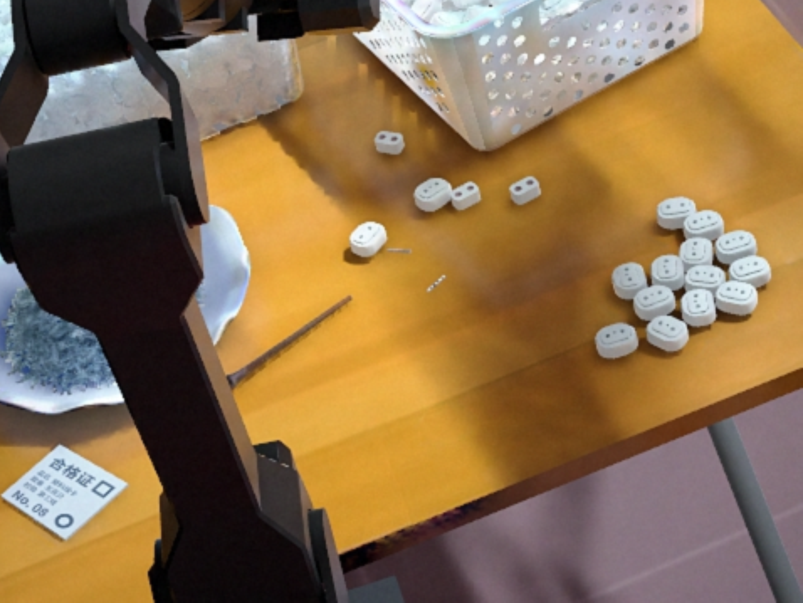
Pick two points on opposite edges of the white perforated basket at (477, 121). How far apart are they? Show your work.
True size ≈ 19.6 cm
Edge pixels: (396, 74), (703, 1)
Size in the image = sqrt((703 - 396)^2 + (74 - 1)^2) = 316 px
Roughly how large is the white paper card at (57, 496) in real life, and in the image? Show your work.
True size ≈ 4.7 cm
Edge pixels: (32, 518), (93, 465)
Size in the image = sqrt((93 - 32)^2 + (518 - 465)^2) = 81 px
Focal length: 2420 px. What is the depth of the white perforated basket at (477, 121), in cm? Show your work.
Depth = focal length * true size / size in the image = 2420 * 19.6 / 316 = 150.1 cm
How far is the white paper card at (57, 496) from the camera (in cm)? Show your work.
Depth = focal length * true size / size in the image = 2420 * 4.7 / 81 = 140.4 cm
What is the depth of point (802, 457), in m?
1.911
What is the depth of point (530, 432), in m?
1.320
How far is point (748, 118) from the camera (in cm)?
146.0
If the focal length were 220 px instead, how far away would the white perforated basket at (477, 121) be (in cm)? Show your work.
Depth = focal length * true size / size in the image = 220 * 19.6 / 316 = 13.6 cm
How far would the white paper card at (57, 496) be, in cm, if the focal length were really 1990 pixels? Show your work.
Depth = focal length * true size / size in the image = 1990 * 4.7 / 81 = 115.5 cm
